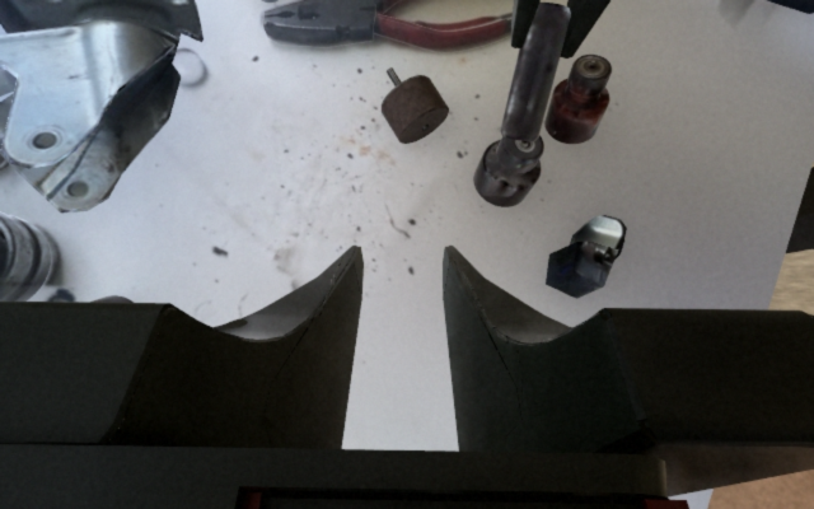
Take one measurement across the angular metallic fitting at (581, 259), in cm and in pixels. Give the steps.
Actual size ≈ 5.6 cm
Opposite edges: (565, 293), (604, 215)
Size in pixels = √((604 − 565)² + (293 − 215)²) = 87 px
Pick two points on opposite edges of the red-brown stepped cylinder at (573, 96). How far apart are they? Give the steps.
Actual size ≈ 3.4 cm
Opposite edges: (553, 90), (607, 108)
Size in pixels = √((607 − 553)² + (108 − 90)²) = 57 px
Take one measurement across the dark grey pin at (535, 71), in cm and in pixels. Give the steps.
Actual size ≈ 1.2 cm
Opposite edges: (515, 66), (554, 76)
Size in pixels = √((554 − 515)² + (76 − 66)²) = 40 px
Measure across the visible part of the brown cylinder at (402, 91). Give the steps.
Actual size ≈ 4.8 cm
Opposite edges: (388, 68), (429, 133)
Size in pixels = √((429 − 388)² + (133 − 68)²) = 77 px
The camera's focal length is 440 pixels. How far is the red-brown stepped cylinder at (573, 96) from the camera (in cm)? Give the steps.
Depth = focal length × actual size ÷ size in pixels = 440 × 3.4 ÷ 57 = 26.2 cm
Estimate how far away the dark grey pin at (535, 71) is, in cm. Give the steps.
Depth = focal length × actual size ÷ size in pixels = 440 × 1.2 ÷ 40 = 13.2 cm
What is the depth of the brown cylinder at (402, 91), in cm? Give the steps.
Depth = focal length × actual size ÷ size in pixels = 440 × 4.8 ÷ 77 = 27.4 cm
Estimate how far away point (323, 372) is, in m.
0.096
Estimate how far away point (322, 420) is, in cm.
9.7
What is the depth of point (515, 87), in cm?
13.1
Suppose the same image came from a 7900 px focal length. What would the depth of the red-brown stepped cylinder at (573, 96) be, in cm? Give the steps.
Depth = focal length × actual size ÷ size in pixels = 7900 × 3.4 ÷ 57 = 471.2 cm
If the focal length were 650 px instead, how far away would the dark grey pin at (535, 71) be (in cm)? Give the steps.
Depth = focal length × actual size ÷ size in pixels = 650 × 1.2 ÷ 40 = 19.5 cm
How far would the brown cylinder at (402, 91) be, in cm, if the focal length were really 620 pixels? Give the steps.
Depth = focal length × actual size ÷ size in pixels = 620 × 4.8 ÷ 77 = 38.6 cm
